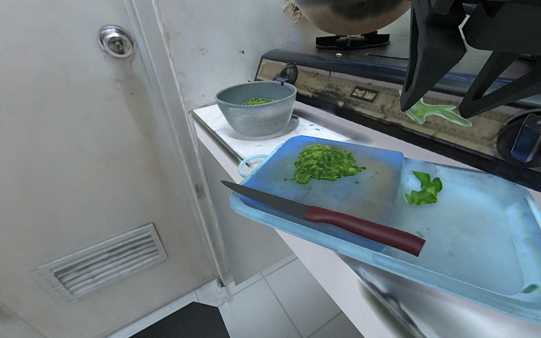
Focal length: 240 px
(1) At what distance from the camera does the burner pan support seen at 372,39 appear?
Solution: 22 inches
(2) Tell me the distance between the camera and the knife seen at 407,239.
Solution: 8 inches
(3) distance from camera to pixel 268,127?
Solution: 17 inches
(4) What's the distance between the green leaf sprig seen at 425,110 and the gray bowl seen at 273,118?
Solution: 10 inches
